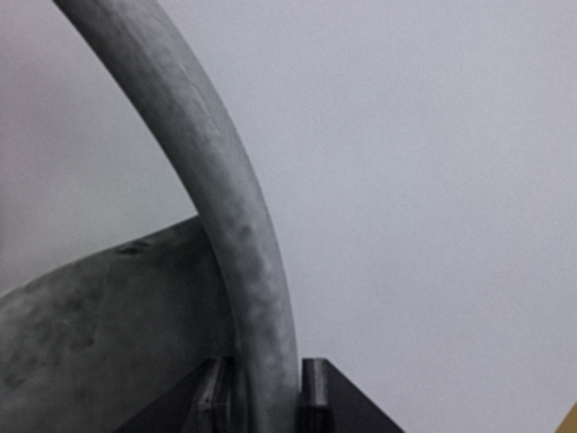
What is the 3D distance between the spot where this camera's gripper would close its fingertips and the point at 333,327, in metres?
0.100

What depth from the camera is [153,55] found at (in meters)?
0.076

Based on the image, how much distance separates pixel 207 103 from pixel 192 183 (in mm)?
16

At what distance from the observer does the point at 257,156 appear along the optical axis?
186mm

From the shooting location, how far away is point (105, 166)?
0.182 meters

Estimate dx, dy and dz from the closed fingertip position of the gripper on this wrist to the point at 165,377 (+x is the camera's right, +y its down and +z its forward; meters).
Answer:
(-0.029, -0.004, 0.010)

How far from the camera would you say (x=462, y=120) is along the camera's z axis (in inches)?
7.50

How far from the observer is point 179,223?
11.4 centimetres

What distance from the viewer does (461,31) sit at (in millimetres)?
184

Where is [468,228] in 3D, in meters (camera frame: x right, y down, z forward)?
(0.084, 0.006, 0.199)

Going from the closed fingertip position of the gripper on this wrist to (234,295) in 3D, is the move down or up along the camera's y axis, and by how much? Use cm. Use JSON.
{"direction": "up", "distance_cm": 3.1}

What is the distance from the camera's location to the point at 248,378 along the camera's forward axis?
0.090 m

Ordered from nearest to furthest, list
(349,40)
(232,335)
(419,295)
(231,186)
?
(231,186) < (232,335) < (349,40) < (419,295)

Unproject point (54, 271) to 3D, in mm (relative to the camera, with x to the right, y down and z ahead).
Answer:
(-61, 14, 110)

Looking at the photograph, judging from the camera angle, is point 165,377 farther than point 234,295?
Yes

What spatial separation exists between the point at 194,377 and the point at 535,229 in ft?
0.586

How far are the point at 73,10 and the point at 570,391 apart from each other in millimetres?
264

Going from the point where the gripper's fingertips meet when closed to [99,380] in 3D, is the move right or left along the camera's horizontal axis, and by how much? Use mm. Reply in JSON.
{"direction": "left", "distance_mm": 45}

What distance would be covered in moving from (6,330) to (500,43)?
208 millimetres

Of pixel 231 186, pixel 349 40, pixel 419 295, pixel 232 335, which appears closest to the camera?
pixel 231 186

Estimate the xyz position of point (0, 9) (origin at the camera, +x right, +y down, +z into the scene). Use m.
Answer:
(-0.114, -0.082, 0.169)

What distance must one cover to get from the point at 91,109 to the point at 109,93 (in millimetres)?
10

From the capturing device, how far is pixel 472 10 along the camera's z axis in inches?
7.19

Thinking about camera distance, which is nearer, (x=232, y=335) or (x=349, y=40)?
(x=232, y=335)

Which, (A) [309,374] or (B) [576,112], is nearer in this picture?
(A) [309,374]

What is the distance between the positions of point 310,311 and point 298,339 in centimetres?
1.5

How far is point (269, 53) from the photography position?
17.9 centimetres
